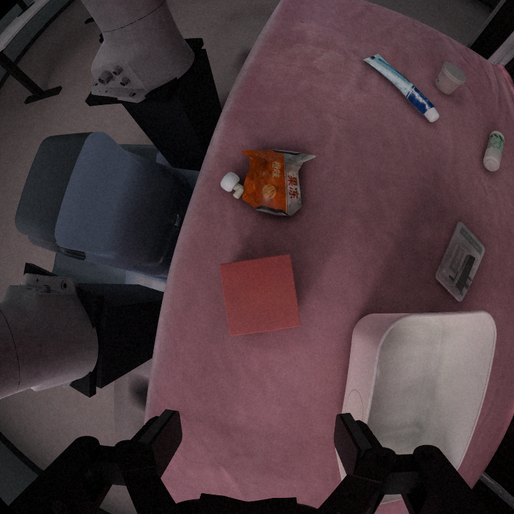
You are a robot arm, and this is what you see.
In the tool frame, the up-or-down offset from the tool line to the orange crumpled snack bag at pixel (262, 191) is 19.1 centimeters up.
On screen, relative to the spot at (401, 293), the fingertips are lower.
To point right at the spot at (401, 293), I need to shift 18.9 centimeters to the right and 6.3 centimeters up.
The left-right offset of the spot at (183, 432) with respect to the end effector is 11.9 centimeters to the left.
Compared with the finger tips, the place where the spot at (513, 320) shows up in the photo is higher.
